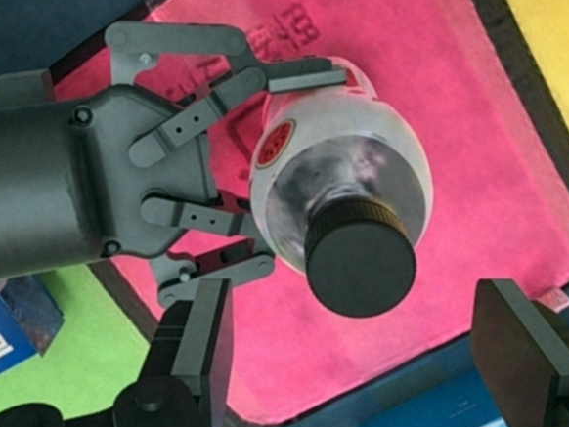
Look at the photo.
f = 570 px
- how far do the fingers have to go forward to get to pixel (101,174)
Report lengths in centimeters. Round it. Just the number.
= 12
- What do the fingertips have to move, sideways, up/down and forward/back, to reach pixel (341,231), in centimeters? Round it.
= left 0, up 1, forward 2
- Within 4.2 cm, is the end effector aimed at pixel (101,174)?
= no
